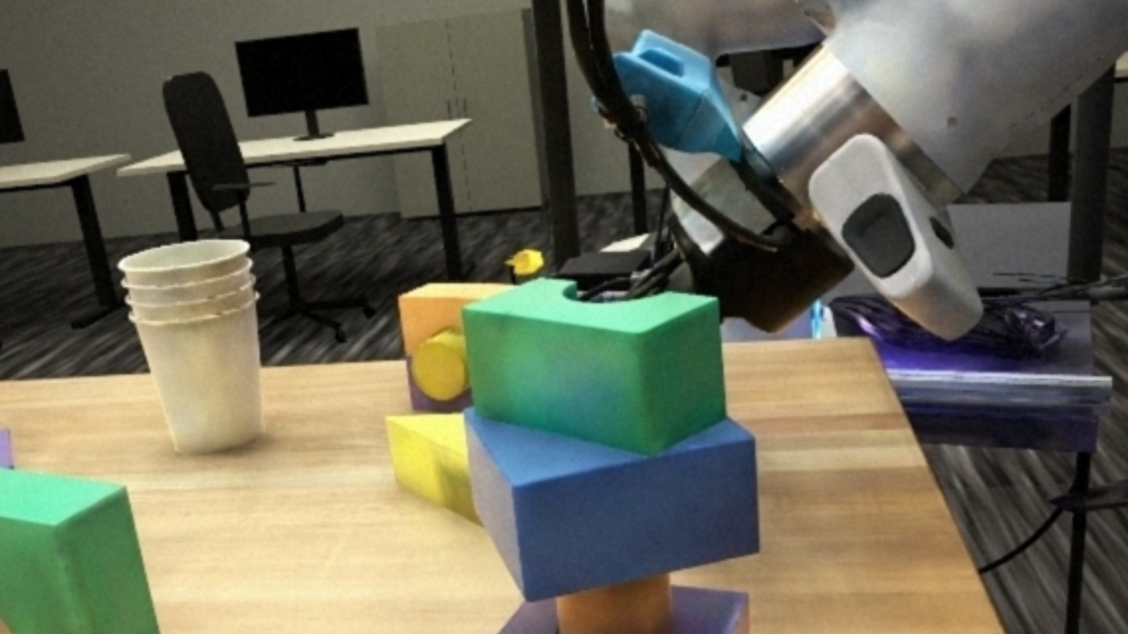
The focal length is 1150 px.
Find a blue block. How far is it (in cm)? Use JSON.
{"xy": [569, 492], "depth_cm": 32.7}
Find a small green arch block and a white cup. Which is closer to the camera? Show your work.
Small green arch block: pixel (585, 353), depth ≈ 33.5 cm
White cup: pixel (221, 252), depth ≈ 72.9 cm
Comparison: 33.5 < 72.9
Closer to the camera: small green arch block
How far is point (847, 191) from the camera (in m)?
0.452
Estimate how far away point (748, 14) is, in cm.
94.0
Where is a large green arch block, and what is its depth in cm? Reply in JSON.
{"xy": [68, 571], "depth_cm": 43.8}
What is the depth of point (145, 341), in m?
0.687
